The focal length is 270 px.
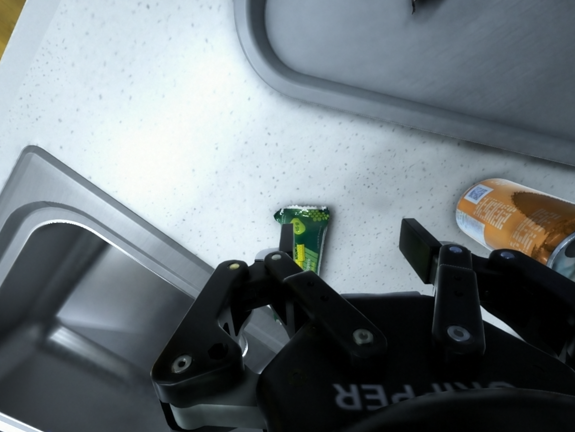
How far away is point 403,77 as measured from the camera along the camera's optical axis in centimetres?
21.5

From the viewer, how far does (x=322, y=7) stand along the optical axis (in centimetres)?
20.0

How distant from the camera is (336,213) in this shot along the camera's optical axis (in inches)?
10.30

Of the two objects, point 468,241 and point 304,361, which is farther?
point 468,241

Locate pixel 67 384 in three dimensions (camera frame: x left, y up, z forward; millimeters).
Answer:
(373, -285, 457)

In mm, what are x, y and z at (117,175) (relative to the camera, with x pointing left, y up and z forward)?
(159, 38, 253)

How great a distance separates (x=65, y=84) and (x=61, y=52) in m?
0.023

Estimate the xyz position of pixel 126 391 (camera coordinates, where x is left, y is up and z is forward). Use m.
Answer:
(0.303, -0.329, 0.504)

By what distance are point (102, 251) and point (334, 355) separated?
0.464m

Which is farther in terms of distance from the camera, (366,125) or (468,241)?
(468,241)

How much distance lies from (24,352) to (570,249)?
0.704 m

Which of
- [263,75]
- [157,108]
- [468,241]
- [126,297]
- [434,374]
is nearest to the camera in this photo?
[434,374]

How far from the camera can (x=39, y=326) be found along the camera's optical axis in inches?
18.46

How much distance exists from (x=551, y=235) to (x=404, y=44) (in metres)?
0.169

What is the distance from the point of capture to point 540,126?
0.740 ft

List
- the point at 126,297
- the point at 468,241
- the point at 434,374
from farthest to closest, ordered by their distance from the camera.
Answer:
the point at 126,297, the point at 468,241, the point at 434,374

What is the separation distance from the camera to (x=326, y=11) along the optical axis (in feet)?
0.658

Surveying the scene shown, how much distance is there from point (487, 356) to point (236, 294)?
0.288 feet

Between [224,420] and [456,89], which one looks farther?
[456,89]

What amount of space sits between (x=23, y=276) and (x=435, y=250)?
1.467 feet

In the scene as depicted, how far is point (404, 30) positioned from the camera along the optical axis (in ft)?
0.667

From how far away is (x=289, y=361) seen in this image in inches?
2.92

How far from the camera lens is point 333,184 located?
0.251 metres
